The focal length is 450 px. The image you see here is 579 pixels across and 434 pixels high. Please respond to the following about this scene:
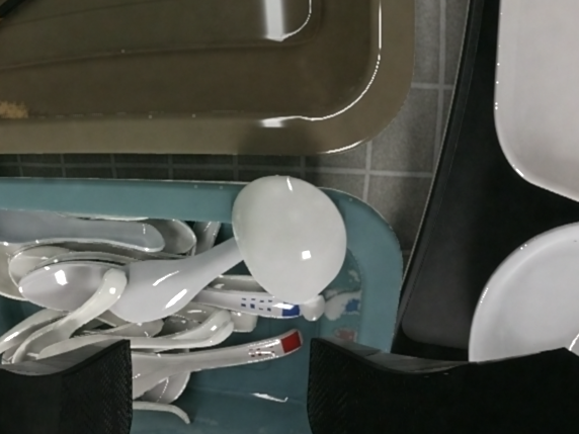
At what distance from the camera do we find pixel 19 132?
0.153 meters

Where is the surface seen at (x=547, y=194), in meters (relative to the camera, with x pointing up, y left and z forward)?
(0.012, -0.147, 0.226)

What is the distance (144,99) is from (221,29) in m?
0.077

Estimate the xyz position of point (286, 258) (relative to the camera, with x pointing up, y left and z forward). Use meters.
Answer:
(-0.013, 0.001, 0.145)

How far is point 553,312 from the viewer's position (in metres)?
0.250

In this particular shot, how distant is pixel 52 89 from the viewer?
7.10 inches

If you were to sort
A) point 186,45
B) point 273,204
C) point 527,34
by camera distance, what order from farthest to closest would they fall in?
point 186,45 > point 527,34 > point 273,204

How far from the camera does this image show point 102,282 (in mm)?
222

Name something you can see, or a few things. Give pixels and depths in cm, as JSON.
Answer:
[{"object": "white spoon", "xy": [293, 227], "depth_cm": 13.9}]

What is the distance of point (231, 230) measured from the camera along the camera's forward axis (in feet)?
0.849

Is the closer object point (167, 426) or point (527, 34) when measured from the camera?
point (527, 34)

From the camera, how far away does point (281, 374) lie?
0.990 feet

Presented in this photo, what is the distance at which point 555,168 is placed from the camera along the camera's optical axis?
20.0 cm

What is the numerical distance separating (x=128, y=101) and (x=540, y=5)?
19.5cm

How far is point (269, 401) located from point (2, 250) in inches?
8.87

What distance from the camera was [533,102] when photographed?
0.195m

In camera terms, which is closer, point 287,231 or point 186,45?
point 287,231

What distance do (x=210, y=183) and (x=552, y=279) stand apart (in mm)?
215
